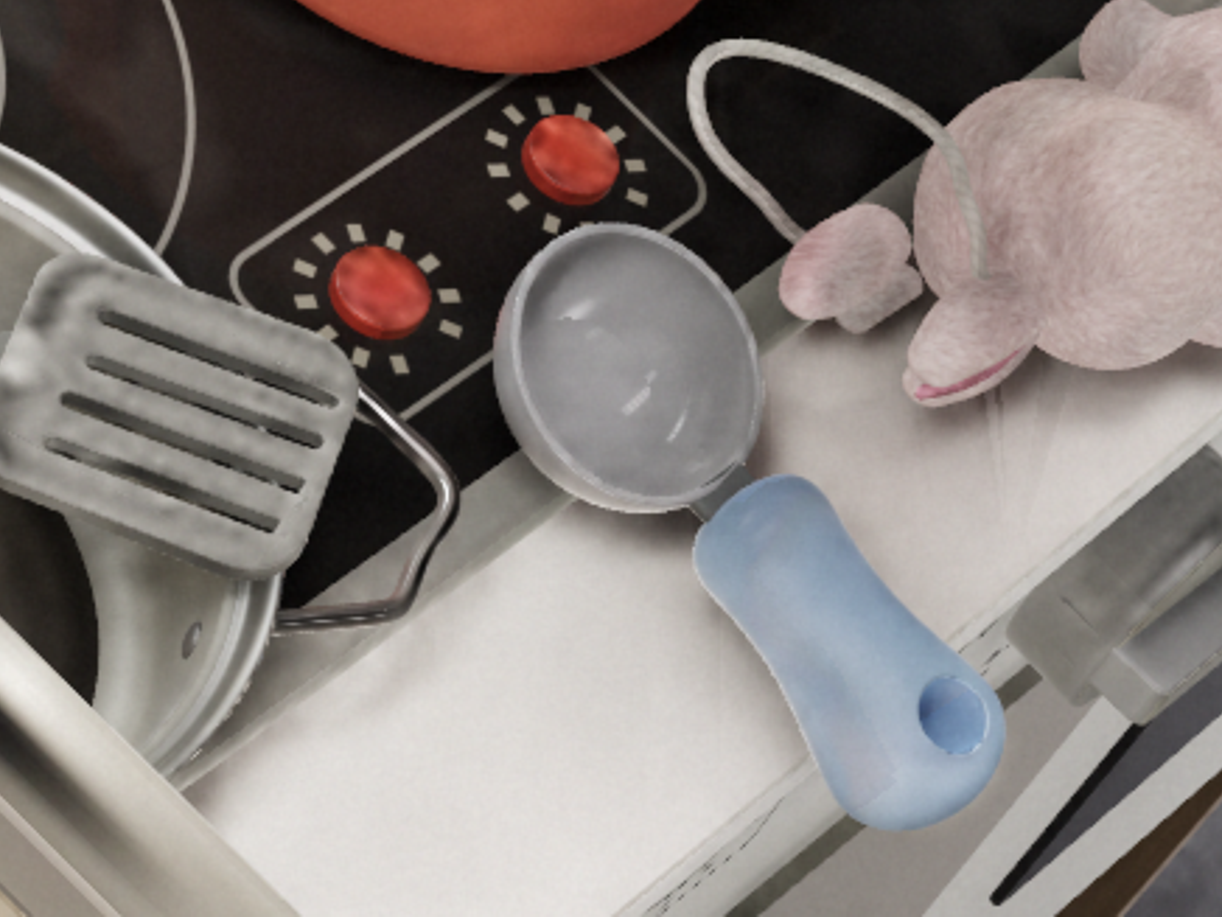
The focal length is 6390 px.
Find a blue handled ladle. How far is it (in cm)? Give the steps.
Position in the image: (618, 416)
Endpoints: (544, 246), (930, 826)
Size in the image = sqrt((930 - 544)^2 + (826 - 246)^2) = 697 px
True size: about 8.3 cm
Depth = focal length * true size / size in the image = 6390 * 8.3 / 697 = 76.1 cm
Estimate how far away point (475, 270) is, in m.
0.78
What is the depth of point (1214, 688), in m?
1.17
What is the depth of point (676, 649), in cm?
76.4
